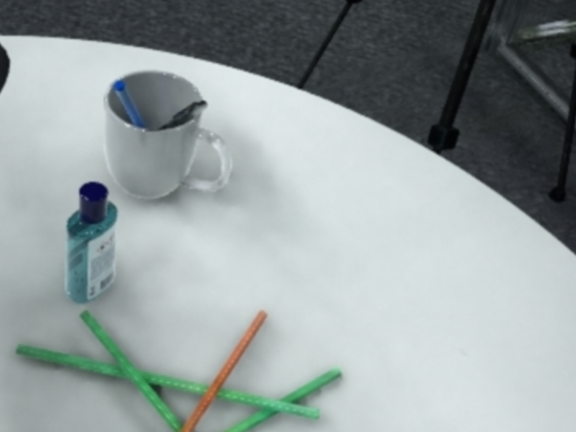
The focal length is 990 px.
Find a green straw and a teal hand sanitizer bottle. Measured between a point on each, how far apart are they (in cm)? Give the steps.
Green straw: pixel (83, 361), depth ~ 79.7 cm
Teal hand sanitizer bottle: pixel (88, 250), depth ~ 80.5 cm
Gap across the image ~ 8.8 cm
Depth gap = 80.5 - 79.7 = 0.8 cm
Distance = sqrt(gap across the image**2 + depth gap**2) = sqrt(8.8**2 + 0.8**2) = 8.8 cm
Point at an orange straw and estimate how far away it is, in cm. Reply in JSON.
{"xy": [189, 424], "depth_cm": 74.6}
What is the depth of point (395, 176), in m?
1.010
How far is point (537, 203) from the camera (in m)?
2.111
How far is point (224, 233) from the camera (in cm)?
92.9
